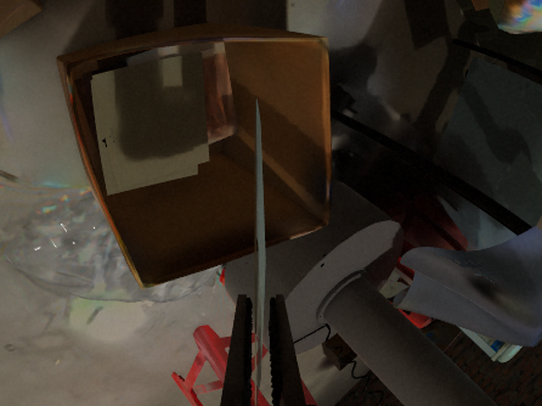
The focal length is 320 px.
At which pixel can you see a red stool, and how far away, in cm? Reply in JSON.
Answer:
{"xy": [216, 344], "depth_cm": 99.0}

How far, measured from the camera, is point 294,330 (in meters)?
0.803

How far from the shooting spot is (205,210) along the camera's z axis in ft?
1.715

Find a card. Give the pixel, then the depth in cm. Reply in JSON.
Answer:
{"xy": [148, 91], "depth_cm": 43.7}

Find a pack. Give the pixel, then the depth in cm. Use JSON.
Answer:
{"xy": [216, 99], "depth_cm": 51.8}

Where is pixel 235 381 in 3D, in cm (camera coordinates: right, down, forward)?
(-1.2, 6.3, 10.2)

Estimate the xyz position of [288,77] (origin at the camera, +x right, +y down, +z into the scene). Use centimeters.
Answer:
(2.6, -17.6, 42.7)

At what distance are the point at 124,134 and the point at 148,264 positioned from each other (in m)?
0.202

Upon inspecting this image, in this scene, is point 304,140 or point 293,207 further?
point 293,207

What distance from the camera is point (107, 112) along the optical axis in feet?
1.364

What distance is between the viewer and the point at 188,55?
0.441m

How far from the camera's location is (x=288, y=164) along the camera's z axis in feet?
1.711

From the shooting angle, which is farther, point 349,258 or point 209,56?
point 349,258

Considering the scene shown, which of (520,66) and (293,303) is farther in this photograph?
(520,66)

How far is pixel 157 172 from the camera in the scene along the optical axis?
518mm

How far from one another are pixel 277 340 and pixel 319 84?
13.35 inches

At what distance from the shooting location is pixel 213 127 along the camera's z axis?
1.785 feet

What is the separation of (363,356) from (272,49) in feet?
2.295

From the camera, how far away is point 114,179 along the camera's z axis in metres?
0.480

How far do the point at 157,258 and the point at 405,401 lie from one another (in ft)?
2.098
